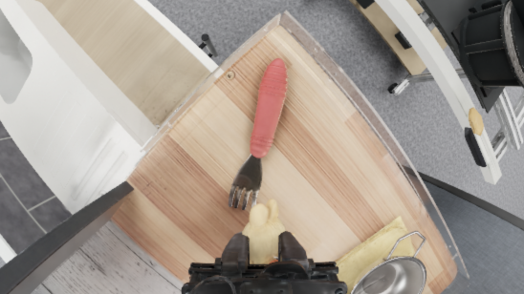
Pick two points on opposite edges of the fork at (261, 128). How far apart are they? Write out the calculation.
Real size ≈ 12.4 cm
Endpoints: (243, 195), (281, 59)
Size in the image = √((281 - 243)² + (195 - 59)²) = 141 px
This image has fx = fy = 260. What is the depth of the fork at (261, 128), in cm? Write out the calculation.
Distance from the camera = focal length × real size / size in the image = 260 × 12.4 / 141 = 22.9 cm
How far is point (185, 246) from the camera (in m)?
0.252
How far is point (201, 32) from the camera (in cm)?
73.2
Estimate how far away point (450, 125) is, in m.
0.826
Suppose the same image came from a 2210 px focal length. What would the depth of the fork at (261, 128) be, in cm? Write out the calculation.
Distance from the camera = focal length × real size / size in the image = 2210 × 12.4 / 141 = 194.4 cm
